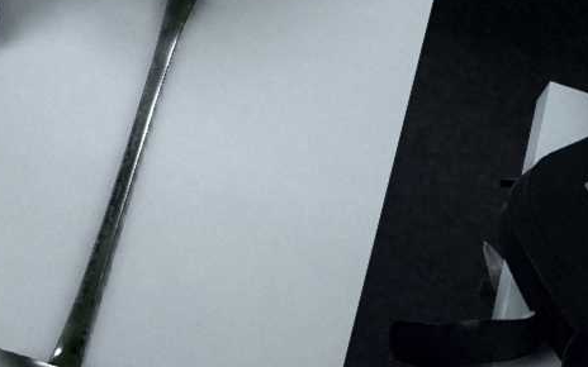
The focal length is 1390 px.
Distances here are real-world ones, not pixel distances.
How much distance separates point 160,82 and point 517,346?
25.5 cm

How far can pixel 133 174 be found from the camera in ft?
2.565

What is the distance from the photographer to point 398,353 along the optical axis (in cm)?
81.1

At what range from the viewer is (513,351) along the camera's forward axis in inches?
28.79

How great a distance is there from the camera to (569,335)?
753 mm

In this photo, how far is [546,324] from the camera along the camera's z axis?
2.501ft

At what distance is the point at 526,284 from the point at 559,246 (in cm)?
5.4

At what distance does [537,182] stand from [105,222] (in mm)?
232

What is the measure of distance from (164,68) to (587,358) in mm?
292

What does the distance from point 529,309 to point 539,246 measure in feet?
0.176

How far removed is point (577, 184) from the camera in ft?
2.413

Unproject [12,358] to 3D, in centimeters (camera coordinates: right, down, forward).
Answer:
(-13.1, 8.2, 63.7)

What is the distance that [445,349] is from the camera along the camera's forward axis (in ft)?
2.528

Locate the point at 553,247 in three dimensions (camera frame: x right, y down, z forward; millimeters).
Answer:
(131, 33, 721)

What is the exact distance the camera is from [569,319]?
2.434ft

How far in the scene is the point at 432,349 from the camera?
78.3 cm

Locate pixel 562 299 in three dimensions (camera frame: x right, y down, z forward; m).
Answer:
(0.138, 0.060, 0.736)
